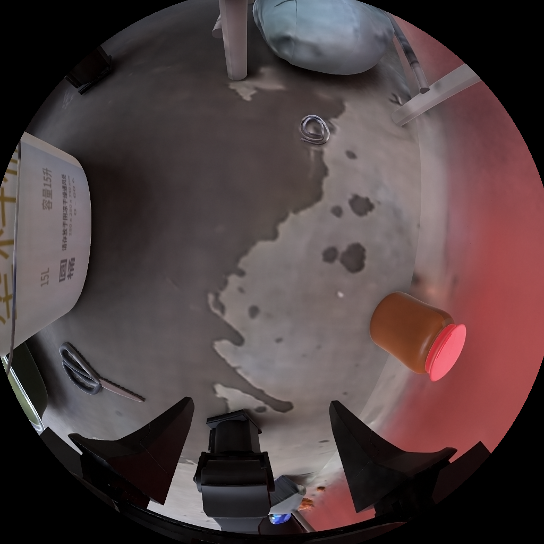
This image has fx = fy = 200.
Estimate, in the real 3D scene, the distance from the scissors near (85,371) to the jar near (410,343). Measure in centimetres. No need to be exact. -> 45 cm
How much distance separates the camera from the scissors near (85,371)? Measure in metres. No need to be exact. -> 0.18 m
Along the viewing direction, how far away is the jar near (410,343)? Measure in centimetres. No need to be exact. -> 16 cm
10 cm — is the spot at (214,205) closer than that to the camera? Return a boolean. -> false
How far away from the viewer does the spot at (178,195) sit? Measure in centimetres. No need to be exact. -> 18 cm
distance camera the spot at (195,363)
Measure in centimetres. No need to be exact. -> 21 cm
